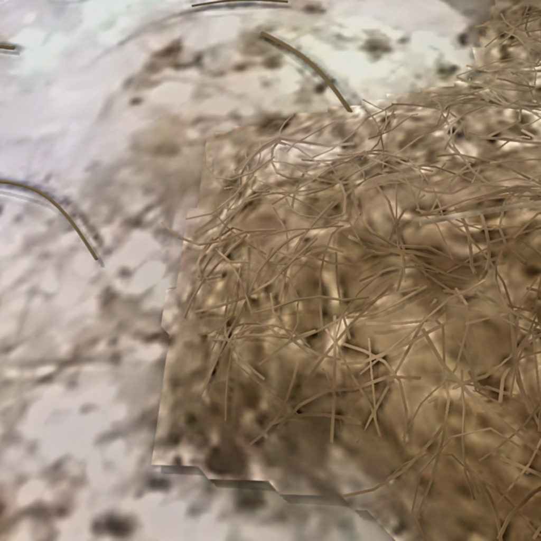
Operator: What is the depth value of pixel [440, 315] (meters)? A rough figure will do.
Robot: Roughly 0.11 m
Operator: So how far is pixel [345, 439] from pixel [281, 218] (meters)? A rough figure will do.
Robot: Roughly 0.05 m
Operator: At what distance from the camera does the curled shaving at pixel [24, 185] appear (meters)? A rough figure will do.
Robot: Roughly 0.17 m
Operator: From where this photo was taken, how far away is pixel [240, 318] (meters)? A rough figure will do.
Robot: Roughly 0.13 m
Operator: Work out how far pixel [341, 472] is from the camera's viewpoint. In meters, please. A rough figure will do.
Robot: Roughly 0.12 m
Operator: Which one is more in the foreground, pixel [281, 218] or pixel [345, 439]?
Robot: Pixel [345, 439]
